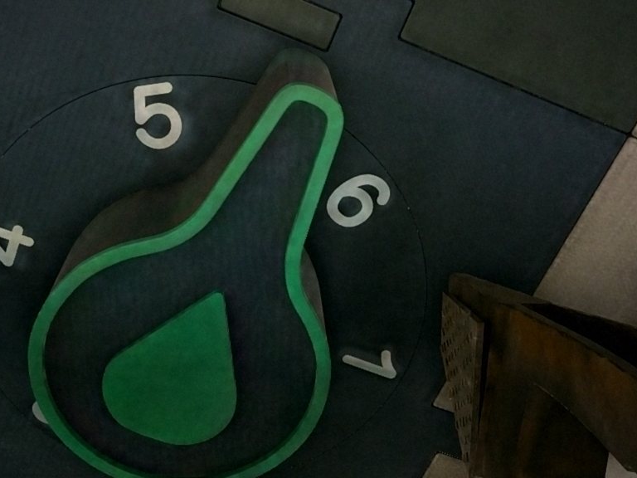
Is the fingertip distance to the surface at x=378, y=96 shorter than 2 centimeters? no
